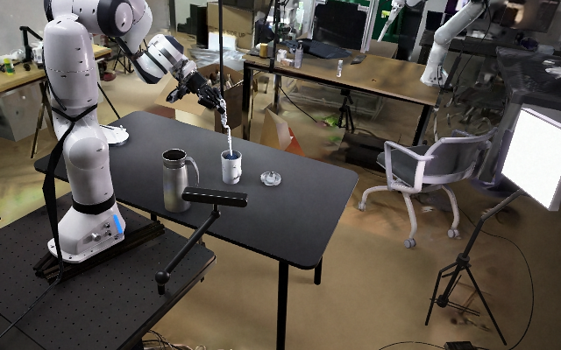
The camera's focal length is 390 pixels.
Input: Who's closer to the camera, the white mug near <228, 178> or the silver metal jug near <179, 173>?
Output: the silver metal jug
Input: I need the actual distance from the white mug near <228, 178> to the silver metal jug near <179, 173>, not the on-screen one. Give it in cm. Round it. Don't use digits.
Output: twenty-nine centimetres
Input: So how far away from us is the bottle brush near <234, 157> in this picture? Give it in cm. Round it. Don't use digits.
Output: one hundred sixty-three centimetres
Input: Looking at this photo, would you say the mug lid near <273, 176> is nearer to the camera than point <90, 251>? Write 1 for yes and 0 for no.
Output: 0
